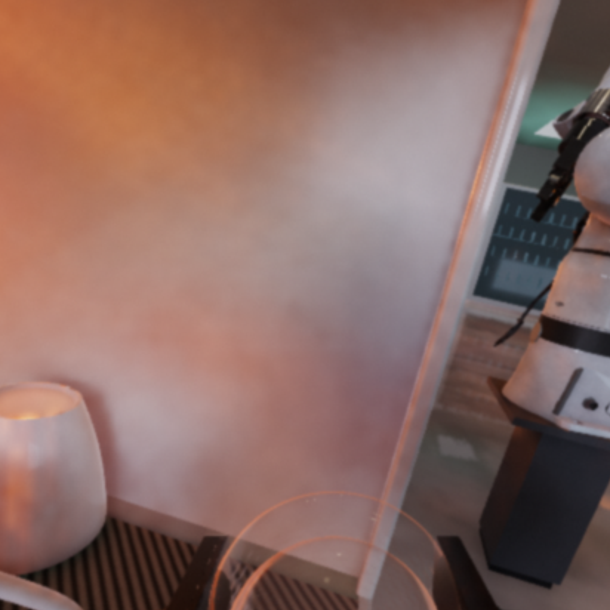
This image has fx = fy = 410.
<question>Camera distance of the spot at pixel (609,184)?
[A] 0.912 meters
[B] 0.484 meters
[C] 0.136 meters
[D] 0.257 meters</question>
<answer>B</answer>
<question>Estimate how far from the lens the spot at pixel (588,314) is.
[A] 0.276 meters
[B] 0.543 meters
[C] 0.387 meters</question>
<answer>B</answer>
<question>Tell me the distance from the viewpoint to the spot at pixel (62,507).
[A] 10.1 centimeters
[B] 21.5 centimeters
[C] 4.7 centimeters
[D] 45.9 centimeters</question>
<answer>B</answer>
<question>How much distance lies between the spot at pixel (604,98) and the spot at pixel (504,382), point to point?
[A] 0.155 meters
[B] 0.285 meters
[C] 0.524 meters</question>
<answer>C</answer>
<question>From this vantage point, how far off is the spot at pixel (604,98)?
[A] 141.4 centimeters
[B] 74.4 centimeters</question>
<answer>B</answer>
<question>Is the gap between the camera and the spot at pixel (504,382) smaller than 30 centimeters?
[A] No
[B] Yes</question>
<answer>A</answer>
